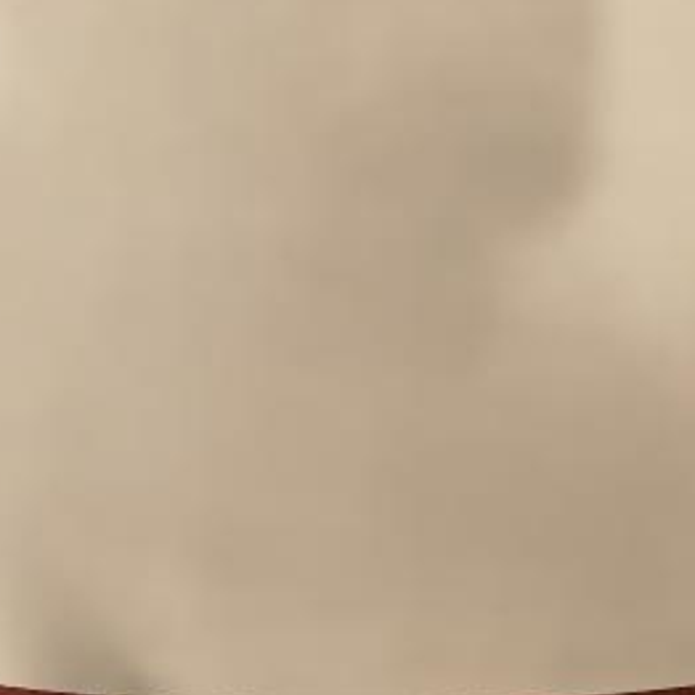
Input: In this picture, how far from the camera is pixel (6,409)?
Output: That's 78 mm.
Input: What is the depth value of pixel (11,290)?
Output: It's about 75 mm away.
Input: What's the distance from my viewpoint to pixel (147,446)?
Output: It's about 76 mm away.
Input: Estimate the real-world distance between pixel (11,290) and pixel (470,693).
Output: Best guess: 73 mm.
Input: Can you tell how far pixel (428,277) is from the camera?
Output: It's 67 mm away.
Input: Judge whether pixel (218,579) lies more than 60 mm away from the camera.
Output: Yes.
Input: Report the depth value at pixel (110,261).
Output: It's roughly 72 mm from the lens.
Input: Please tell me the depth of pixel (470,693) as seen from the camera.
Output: Maybe 77 mm.
